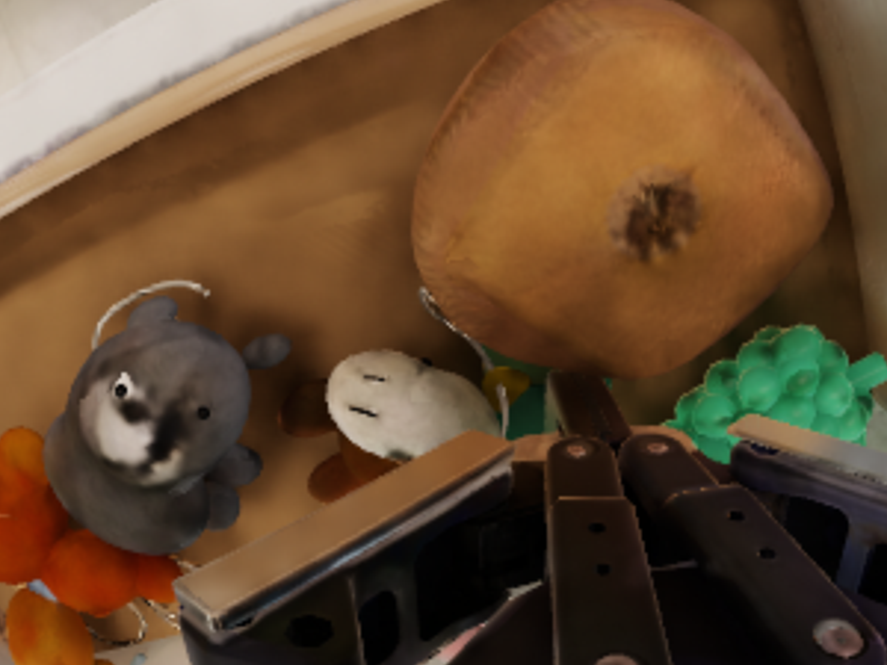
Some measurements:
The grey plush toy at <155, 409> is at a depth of 6 in.
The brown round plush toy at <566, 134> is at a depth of 5 in.
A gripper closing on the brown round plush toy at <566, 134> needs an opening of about 3 in.
